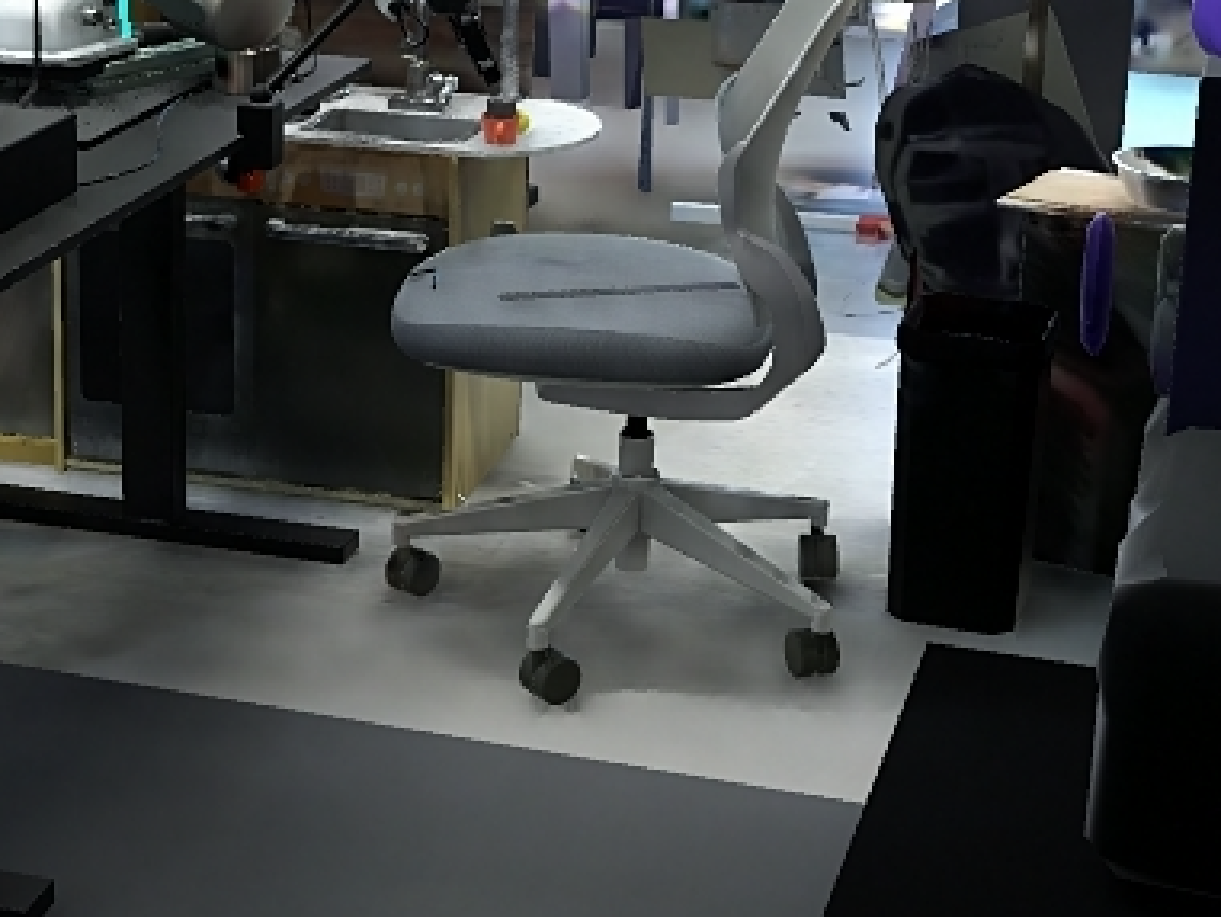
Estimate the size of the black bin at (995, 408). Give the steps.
Actual size ~ 45.4 cm
Opposite edges: (943, 628), (981, 298)
Apparent size = sqrt((981 - 943)**2 + (628 - 298)**2) = 332 px
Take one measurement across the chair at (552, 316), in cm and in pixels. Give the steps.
Actual size ~ 54.1 cm
Opposite edges: (394, 308), (823, 330)
Apparent size = sqrt((823 - 394)**2 + (330 - 308)**2) = 430 px
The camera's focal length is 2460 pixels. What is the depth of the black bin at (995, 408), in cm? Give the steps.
Depth = focal length * actual size / apparent size = 2460 * 45.4 / 332 = 336.4 cm
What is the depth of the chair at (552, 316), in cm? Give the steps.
Depth = focal length * actual size / apparent size = 2460 * 54.1 / 430 = 309.5 cm
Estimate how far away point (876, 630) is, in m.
3.295
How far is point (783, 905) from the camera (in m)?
2.594
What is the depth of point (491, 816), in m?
2.762
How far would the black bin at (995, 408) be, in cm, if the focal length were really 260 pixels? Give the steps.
Depth = focal length * actual size / apparent size = 260 * 45.4 / 332 = 35.6 cm
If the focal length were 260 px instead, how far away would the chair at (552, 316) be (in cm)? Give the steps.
Depth = focal length * actual size / apparent size = 260 * 54.1 / 430 = 32.7 cm
